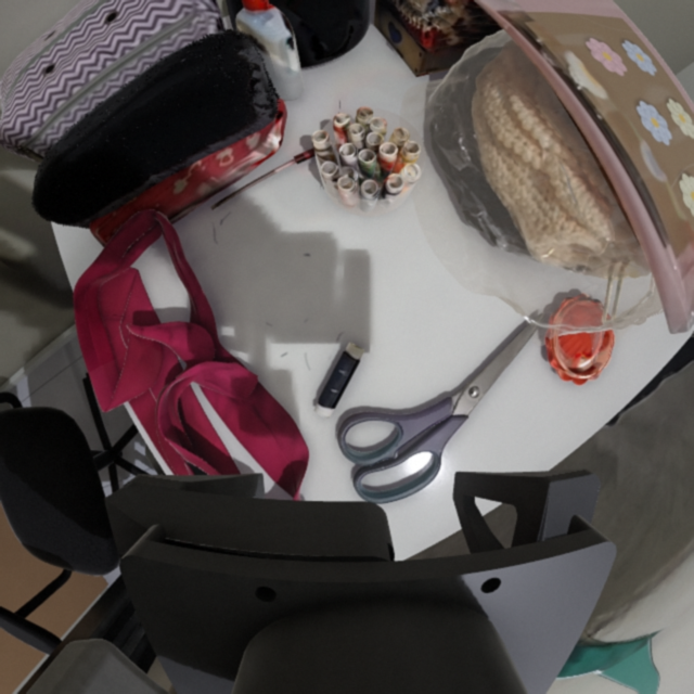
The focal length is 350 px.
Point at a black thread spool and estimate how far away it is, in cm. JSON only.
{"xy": [332, 399], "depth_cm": 26.7}
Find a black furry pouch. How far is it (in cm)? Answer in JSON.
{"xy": [177, 113], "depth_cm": 18.2}
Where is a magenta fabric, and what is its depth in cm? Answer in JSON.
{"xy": [111, 329], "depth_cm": 27.6}
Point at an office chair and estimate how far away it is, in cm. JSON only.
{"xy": [47, 462], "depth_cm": 55.1}
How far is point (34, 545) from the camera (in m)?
0.565
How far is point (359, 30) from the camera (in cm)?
22.9
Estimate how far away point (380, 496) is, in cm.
27.5
